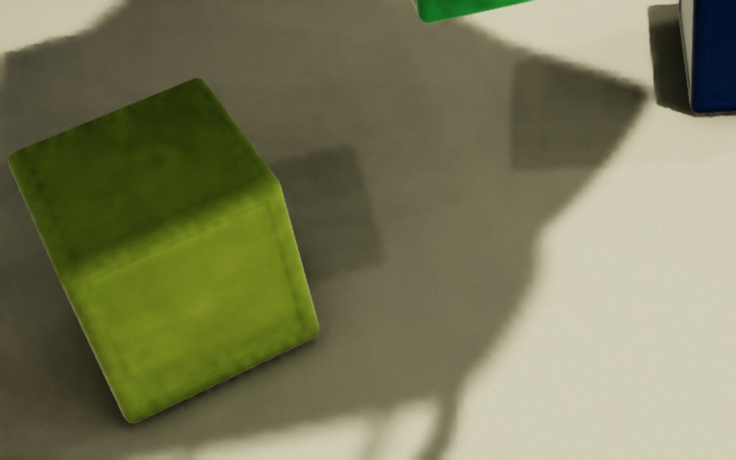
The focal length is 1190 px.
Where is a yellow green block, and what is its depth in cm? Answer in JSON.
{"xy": [194, 263], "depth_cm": 26.9}
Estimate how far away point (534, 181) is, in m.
0.333
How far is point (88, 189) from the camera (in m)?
0.276
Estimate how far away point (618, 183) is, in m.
0.327
